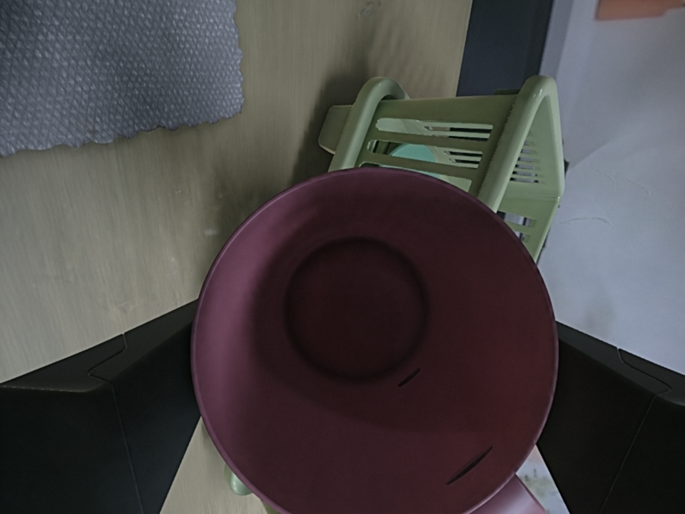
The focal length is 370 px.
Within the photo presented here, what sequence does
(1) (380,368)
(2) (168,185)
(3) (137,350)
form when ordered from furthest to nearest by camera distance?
(2) (168,185) > (1) (380,368) > (3) (137,350)

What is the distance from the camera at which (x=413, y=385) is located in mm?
139

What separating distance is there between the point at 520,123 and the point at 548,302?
19.5 cm

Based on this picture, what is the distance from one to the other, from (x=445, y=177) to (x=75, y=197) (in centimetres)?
42.0

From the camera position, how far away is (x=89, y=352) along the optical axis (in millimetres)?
64

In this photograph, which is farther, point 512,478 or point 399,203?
point 399,203

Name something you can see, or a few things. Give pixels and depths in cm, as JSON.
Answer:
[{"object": "pink cup", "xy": [325, 334], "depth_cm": 16.2}, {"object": "light green dish rack", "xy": [394, 117], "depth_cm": 30.2}]

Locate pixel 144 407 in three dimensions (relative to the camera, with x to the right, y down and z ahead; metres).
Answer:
(-0.035, 0.026, 0.064)

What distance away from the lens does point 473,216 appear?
0.083 m

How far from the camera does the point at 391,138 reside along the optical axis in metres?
0.299

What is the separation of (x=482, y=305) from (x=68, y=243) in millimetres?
242

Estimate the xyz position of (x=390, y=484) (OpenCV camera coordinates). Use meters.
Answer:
(0.012, 0.055, 0.089)

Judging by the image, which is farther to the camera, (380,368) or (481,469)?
(380,368)

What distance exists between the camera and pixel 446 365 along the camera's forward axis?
5.03 inches

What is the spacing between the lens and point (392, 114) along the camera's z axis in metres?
0.304

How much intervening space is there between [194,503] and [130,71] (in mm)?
410

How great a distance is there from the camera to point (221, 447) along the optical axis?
0.074 meters

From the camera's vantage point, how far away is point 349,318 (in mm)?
163
